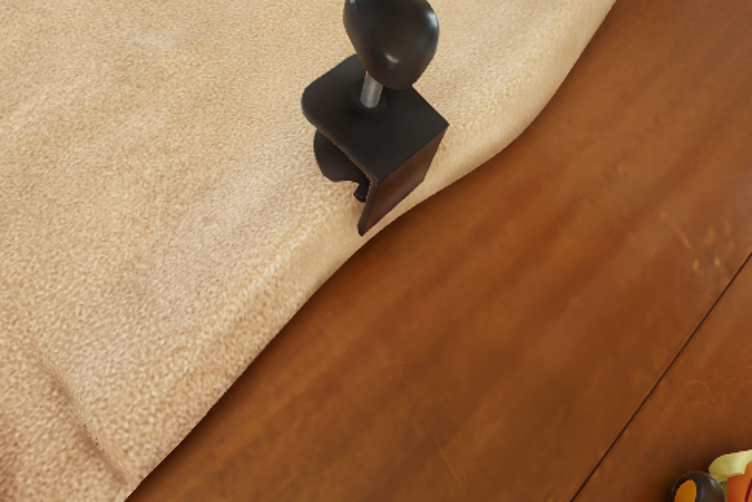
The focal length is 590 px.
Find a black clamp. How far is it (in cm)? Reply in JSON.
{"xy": [368, 119], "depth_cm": 25.7}
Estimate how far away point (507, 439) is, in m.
0.29
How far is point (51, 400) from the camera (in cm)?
24.9
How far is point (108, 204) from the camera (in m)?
0.29
